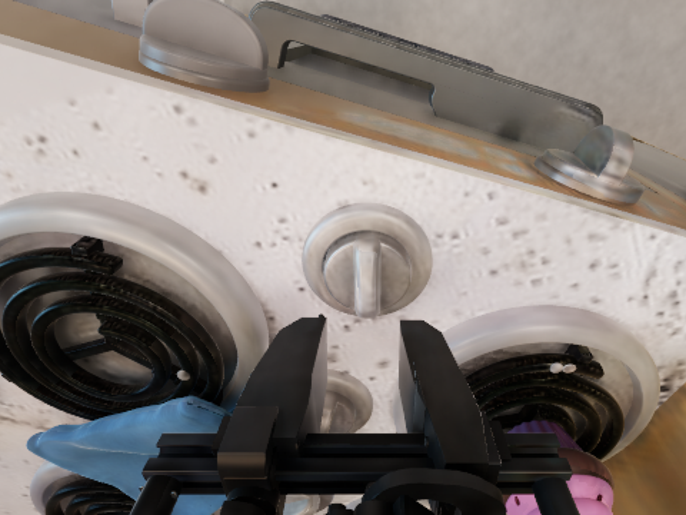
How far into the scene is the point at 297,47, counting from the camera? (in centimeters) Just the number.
38.9
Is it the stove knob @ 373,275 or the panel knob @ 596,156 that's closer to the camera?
stove knob
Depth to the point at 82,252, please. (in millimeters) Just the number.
146
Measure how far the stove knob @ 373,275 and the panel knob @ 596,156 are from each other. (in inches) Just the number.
5.2
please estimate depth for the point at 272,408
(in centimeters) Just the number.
9.1
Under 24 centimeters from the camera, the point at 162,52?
yes
